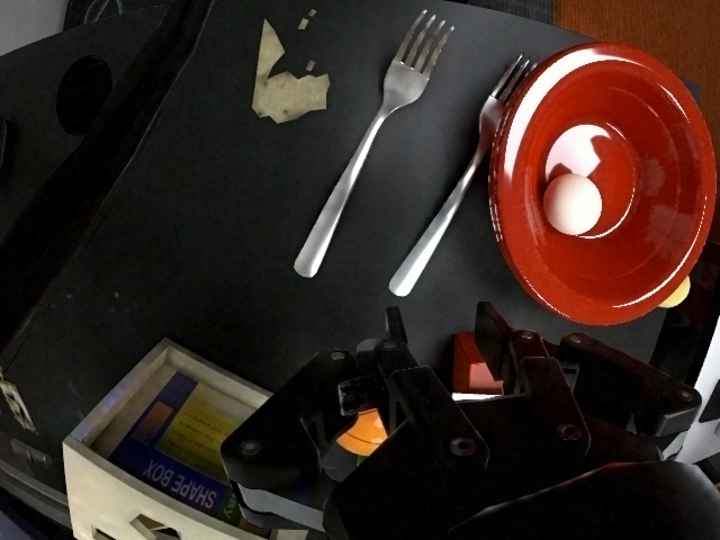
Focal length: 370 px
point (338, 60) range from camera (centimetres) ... 21.4
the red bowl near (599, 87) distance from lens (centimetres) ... 17.5
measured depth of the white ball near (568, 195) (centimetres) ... 19.4
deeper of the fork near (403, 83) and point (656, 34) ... point (656, 34)
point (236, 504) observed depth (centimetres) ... 19.0
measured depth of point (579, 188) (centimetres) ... 19.1
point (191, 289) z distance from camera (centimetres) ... 26.2
